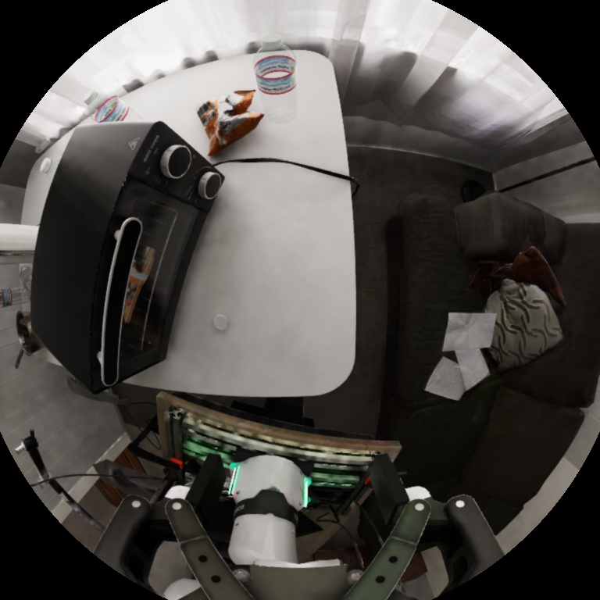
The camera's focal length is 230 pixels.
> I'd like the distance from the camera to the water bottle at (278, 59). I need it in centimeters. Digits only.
17.2
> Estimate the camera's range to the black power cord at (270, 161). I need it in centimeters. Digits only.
30.4
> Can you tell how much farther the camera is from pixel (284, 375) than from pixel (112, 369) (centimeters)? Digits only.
20.7
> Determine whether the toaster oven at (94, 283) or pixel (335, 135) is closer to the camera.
toaster oven at (94, 283)
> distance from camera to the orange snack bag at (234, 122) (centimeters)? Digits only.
28.8
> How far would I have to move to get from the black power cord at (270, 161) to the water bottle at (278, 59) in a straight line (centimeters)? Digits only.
16.4
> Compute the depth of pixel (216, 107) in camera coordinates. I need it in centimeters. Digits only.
28.0
